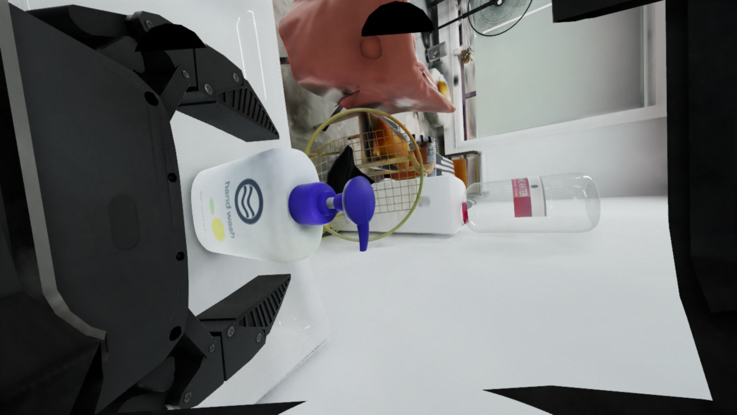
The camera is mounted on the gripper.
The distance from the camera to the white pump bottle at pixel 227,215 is 185 mm.
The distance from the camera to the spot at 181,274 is 67 mm.
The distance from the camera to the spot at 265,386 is 240 mm.
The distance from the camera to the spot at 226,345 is 103 mm.
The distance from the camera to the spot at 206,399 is 213 mm.
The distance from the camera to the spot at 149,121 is 60 mm.
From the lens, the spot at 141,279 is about 56 mm away.
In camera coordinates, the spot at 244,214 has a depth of 169 mm.
